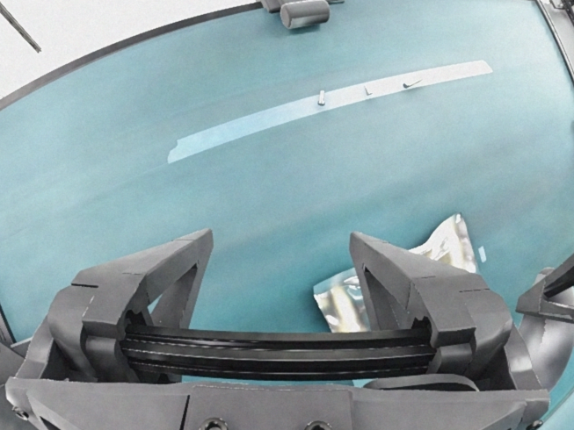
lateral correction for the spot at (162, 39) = Left
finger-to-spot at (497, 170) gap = 32.3 cm
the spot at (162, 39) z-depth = 26.1 cm
